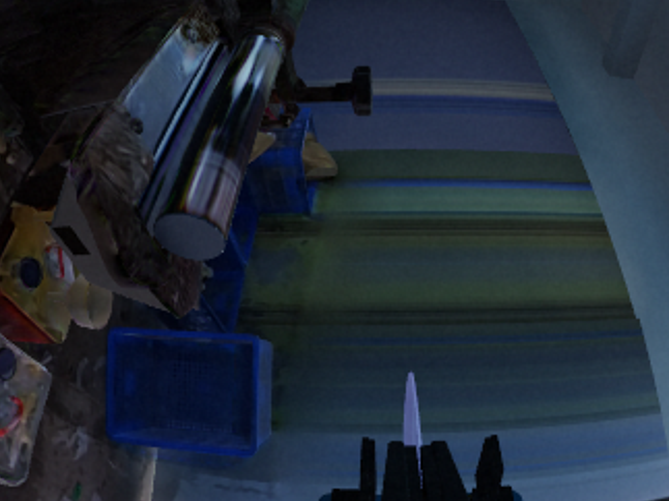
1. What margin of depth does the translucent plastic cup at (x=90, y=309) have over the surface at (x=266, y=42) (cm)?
Approximately 54 centimeters.
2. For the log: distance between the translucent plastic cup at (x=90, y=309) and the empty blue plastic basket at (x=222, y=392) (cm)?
Approximately 110 centimeters.
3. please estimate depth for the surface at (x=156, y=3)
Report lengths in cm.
Approximately 28 centimeters.
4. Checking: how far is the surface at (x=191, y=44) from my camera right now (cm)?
Approximately 26 centimeters.
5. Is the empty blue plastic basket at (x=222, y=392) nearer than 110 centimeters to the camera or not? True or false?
False.
